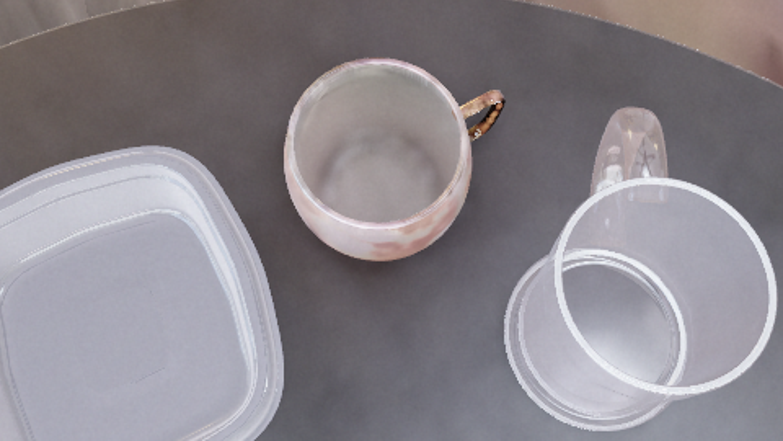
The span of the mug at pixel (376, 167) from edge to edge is 9.1 cm.
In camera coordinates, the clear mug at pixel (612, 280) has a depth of 51.2 cm.
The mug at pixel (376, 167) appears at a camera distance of 56.0 cm.
